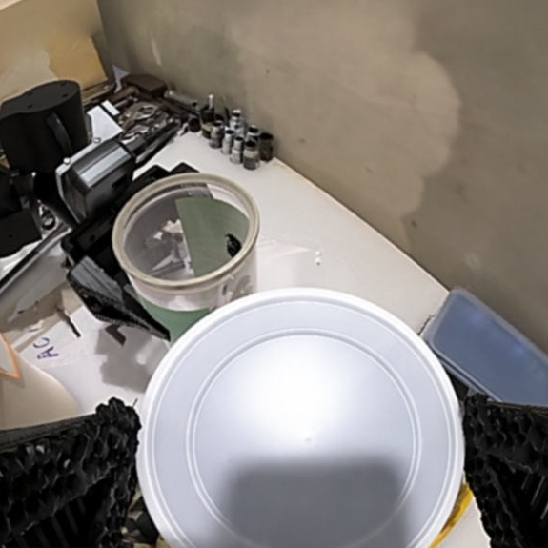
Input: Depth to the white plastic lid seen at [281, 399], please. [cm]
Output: 9.1 cm.
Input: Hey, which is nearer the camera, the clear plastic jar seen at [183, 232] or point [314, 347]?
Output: Point [314, 347].
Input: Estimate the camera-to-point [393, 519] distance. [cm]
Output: 7.3 cm.
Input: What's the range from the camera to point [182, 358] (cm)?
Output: 9.7 cm.
